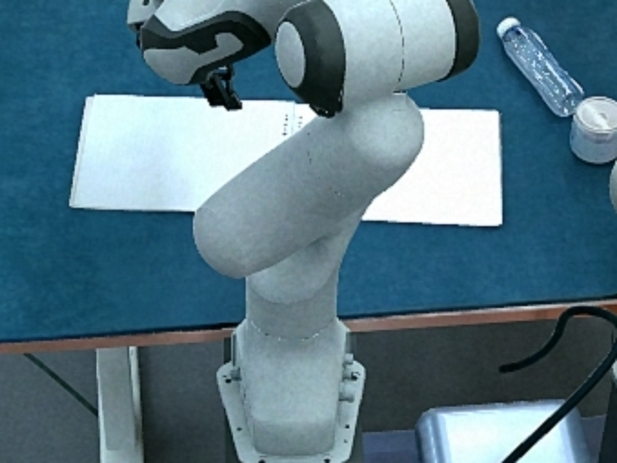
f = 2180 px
[request] Taking depth into account, what's the distance between the clear plastic bottle at <526, 55> and the round container at <603, 148>? (in metres) Answer in JSON.
[reply] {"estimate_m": 0.20}
[request] What's the length of the vector from pixel <22, 206> to pixel <321, 261>? (in metres) Answer in JSON.
[reply] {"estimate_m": 0.58}
[request] Report the depth value at the clear plastic bottle at <526, 55>. (in metres) Answer in JSON.
[reply] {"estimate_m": 3.11}
[request] What's the depth to the round container at <603, 148>? (in metres) Answer in JSON.
[reply] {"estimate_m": 3.00}
[request] Need the farther of pixel <93, 185> and pixel <321, 261> from the camera. Answer in JSON.
[reply] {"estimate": "pixel <93, 185>"}
[request] Estimate how far pixel <239, 378> lies from pixel <430, 442> in the physical scene. (in metres) Answer in JSON.
[reply] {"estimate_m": 0.25}
[request] If I drew a straight line from pixel <410, 216> to pixel <93, 185>, how long would it be? (in metres) Answer in JSON.
[reply] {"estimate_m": 0.44}
[request] How far away does pixel <22, 206> sit from the point where this was shot? (in metres) Answer in JSON.
[reply] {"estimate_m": 2.97}
